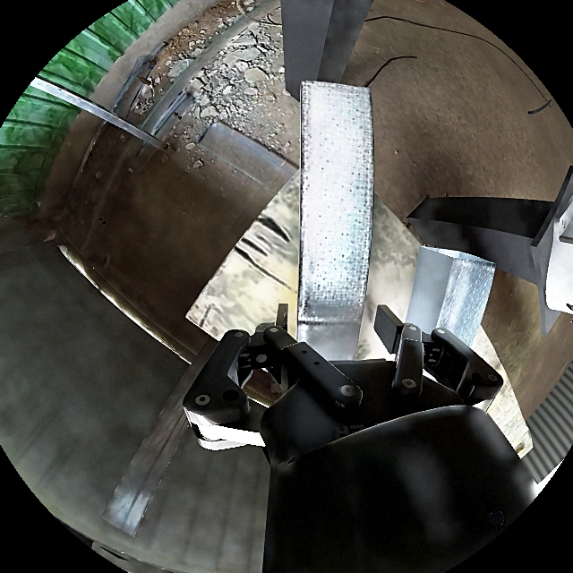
the grey post at pixel (x=143, y=477) depth estimate: 0.260 m
the surface at (x=320, y=349)–the grey post at pixel (x=143, y=477) distance: 0.449 m
distant one of the silver tube at pixel (x=347, y=193), the concrete rubble at pixel (x=229, y=64): the concrete rubble
the surface at (x=168, y=428) camera depth: 0.371 m
the surface at (x=222, y=346) camera distance: 0.102 m
the surface at (x=320, y=349)-the surface at (x=356, y=241) closer to camera: the surface at (x=356, y=241)
est. distance the concrete rubble at pixel (x=229, y=64) to the surface at (x=272, y=389): 1.278 m
sensor-to-surface at (x=272, y=389) distance: 0.899 m
